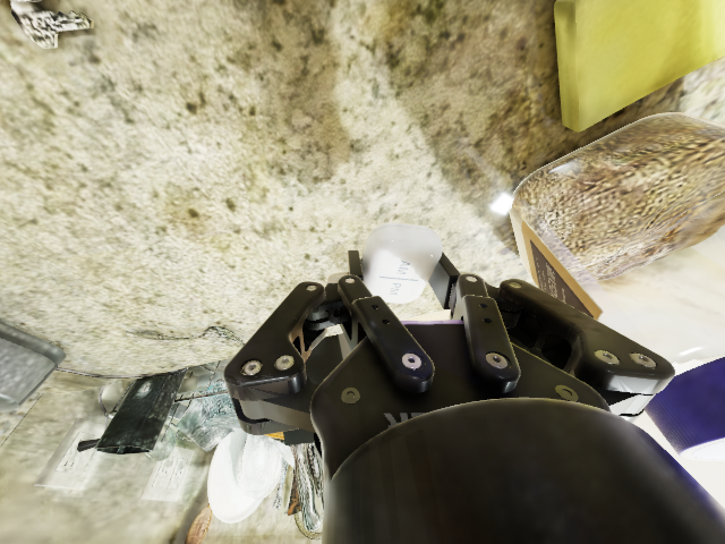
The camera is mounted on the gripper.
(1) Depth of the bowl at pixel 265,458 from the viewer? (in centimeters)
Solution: 65.4 centimeters
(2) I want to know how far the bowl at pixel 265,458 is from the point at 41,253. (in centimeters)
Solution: 65.5 centimeters
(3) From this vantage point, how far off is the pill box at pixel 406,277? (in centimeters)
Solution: 15.5 centimeters
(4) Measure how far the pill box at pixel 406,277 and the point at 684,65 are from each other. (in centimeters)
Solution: 18.9 centimeters
